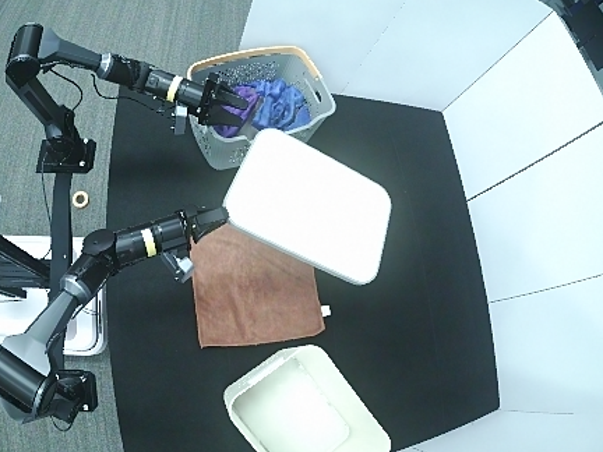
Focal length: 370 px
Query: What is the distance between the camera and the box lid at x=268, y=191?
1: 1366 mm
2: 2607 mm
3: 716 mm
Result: 3: 716 mm
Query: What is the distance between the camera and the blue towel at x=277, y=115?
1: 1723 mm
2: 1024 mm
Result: 2: 1024 mm
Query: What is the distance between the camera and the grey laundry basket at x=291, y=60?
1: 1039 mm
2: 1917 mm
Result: 1: 1039 mm
